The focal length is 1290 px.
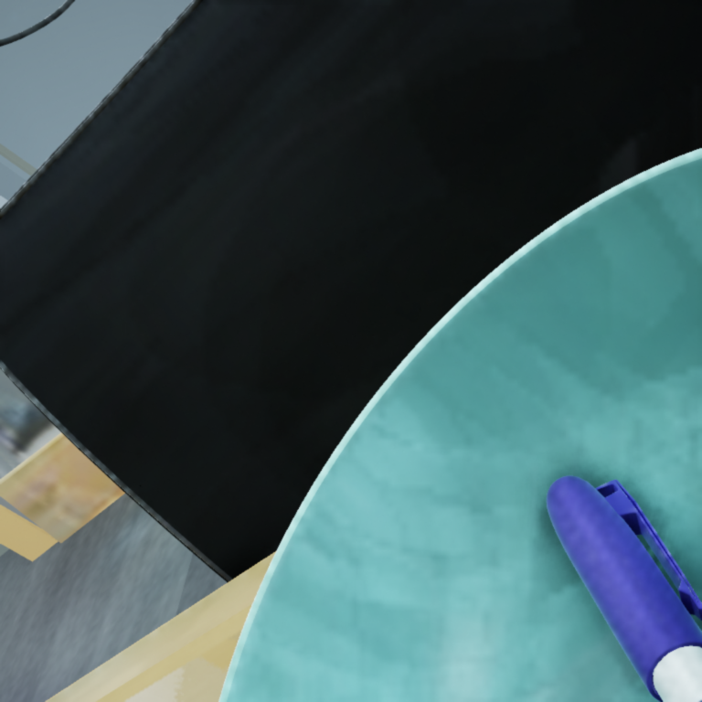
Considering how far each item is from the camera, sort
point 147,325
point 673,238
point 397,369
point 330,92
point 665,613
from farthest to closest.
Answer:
point 147,325, point 330,92, point 397,369, point 673,238, point 665,613

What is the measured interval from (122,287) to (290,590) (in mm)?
214

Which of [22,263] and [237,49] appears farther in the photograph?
[22,263]

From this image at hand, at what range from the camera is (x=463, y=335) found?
275 mm

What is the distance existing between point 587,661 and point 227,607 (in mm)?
199

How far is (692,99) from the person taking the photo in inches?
16.46

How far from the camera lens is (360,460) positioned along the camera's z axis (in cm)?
27.9

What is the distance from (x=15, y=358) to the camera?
47.2cm

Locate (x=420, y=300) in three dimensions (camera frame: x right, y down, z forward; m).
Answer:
(0.024, -0.018, 0.455)

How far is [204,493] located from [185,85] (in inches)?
5.75

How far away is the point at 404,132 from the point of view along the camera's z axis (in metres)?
0.431

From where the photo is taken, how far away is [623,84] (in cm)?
41.7

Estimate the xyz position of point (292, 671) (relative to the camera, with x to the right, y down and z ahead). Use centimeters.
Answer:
(-1.2, 6.6, 26.6)

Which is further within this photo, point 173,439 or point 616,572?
point 173,439

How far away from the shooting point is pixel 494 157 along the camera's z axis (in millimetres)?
433

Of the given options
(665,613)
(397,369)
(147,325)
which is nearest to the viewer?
(665,613)

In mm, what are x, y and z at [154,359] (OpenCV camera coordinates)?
(-71, 3, 464)

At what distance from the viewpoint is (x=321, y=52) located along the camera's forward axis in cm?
42.6

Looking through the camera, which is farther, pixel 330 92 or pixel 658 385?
pixel 330 92

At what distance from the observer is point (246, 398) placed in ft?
1.530

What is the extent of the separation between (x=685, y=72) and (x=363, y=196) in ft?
0.368

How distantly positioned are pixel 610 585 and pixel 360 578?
0.197 ft
